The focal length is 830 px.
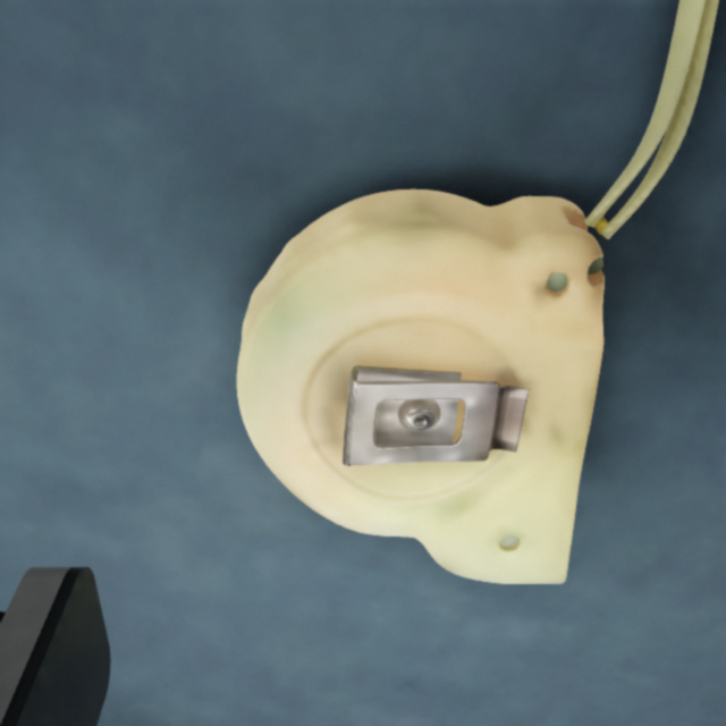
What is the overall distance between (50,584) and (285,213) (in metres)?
0.091

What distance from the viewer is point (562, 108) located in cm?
15.7

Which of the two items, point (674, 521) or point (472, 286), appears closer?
point (472, 286)

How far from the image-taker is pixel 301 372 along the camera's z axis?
145 millimetres

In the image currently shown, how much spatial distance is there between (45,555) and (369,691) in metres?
0.099

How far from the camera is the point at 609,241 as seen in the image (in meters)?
0.171

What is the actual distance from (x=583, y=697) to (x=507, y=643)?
33mm

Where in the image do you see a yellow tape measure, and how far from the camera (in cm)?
(435, 317), 14.0 cm

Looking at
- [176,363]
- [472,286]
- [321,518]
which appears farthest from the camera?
[321,518]

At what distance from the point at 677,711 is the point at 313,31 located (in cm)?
21.5

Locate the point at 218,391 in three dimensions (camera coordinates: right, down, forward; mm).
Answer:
(-33, 7, 189)

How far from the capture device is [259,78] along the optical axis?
0.506 ft

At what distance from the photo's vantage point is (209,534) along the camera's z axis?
0.211 meters

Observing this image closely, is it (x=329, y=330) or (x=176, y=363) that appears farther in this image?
(x=176, y=363)

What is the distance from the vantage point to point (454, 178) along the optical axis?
16.4 centimetres

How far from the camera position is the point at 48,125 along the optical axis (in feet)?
0.520

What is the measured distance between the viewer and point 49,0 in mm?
147

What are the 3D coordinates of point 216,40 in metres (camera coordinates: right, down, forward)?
(-0.027, -0.059, 0.151)
